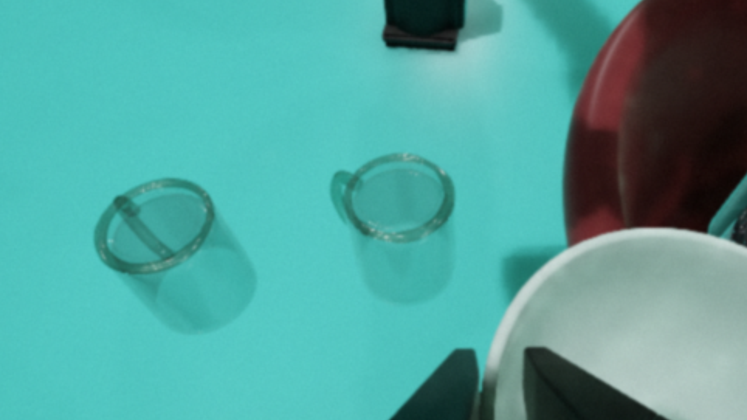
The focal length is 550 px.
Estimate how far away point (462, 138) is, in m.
0.422
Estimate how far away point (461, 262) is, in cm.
35.9
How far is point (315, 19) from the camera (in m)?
0.509
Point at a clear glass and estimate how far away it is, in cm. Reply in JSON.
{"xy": [417, 230], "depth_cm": 28.5}
